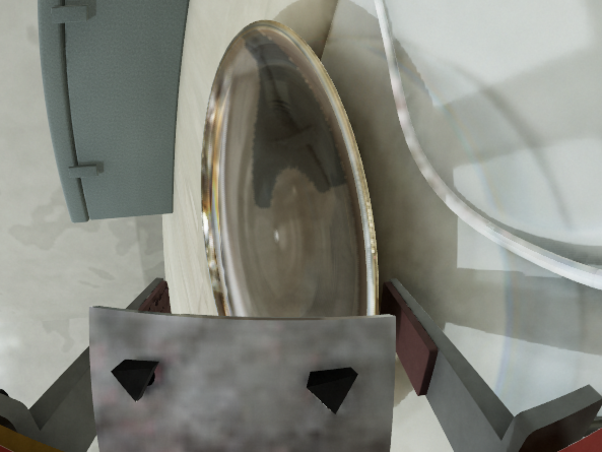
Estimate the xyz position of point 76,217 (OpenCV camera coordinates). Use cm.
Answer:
(-73.6, -1.4, 92.5)

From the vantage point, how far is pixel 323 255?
0.205 m

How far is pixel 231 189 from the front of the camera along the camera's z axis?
1.170ft

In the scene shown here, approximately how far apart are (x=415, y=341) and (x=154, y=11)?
2.666 feet

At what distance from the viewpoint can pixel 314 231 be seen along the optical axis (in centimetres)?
21.4

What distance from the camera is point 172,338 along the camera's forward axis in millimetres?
25

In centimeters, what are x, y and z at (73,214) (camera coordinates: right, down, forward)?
(-73.9, -2.4, 91.1)

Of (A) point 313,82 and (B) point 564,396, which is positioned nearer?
(B) point 564,396

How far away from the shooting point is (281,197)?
255mm

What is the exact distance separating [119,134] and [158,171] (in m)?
0.181

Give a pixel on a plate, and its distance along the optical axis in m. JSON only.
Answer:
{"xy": [323, 248], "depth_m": 0.204}

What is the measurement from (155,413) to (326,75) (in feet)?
0.428

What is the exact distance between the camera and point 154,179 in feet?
3.152

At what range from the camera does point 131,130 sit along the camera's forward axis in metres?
0.805

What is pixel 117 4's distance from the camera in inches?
21.50

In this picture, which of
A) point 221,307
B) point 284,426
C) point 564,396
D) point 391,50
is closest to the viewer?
point 284,426

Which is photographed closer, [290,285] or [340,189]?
[340,189]

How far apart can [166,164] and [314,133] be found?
2.835 ft
